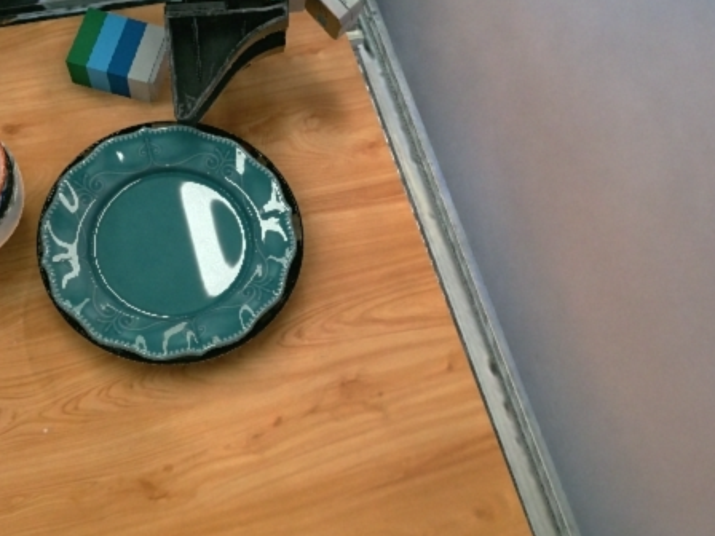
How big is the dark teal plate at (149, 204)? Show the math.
Actual size ≈ 20.4 cm
Edge pixels: (84, 328), (250, 154)
Size in pixels = √((250 - 84)² + (328 - 154)²) = 240 px
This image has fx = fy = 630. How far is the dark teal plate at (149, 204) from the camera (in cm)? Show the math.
Distance = focal length · actual size / size in pixels = 630 · 20.4 / 240 = 53.5 cm
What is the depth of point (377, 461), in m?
0.516
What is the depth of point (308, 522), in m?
0.497
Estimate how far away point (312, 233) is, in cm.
57.3
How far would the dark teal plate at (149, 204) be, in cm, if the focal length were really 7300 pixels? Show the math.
Distance = focal length · actual size / size in pixels = 7300 · 20.4 / 240 = 620.5 cm
